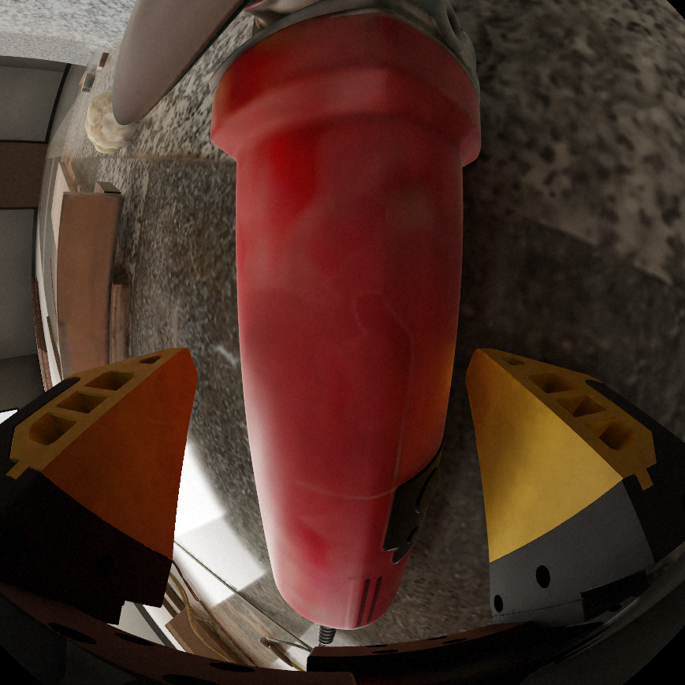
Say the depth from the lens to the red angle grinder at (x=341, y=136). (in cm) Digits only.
5.6
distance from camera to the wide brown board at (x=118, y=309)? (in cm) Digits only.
30.8
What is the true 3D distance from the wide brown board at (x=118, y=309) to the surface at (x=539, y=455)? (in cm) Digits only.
39.8
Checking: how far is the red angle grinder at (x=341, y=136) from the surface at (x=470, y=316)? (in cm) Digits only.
8.2
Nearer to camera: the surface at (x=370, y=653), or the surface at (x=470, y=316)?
surface at (x=370, y=653)
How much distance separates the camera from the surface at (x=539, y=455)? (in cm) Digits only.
5.8
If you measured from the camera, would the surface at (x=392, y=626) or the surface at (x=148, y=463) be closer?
surface at (x=148, y=463)
